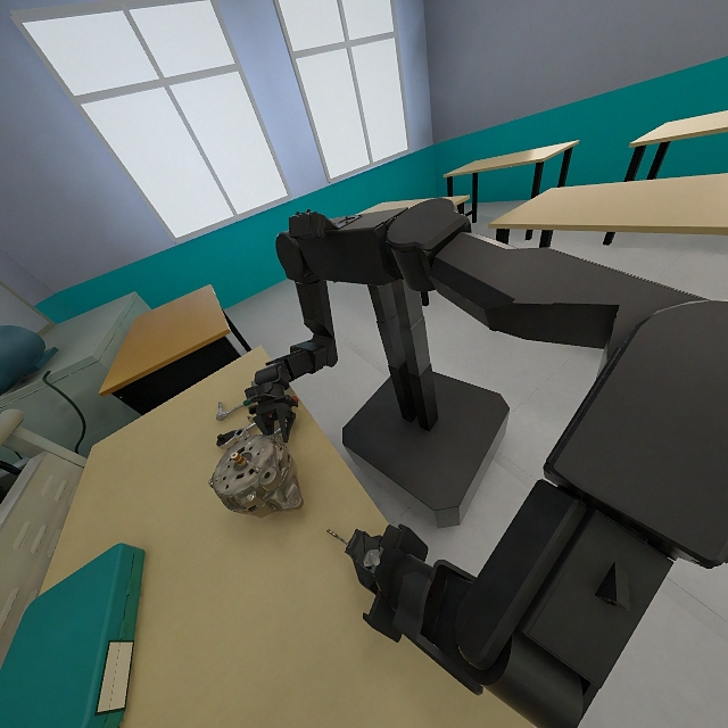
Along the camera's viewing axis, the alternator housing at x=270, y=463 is four hundred four millimetres out.
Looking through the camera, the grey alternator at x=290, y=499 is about four hundred forty millimetres away.
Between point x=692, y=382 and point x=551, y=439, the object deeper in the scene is point x=551, y=439.
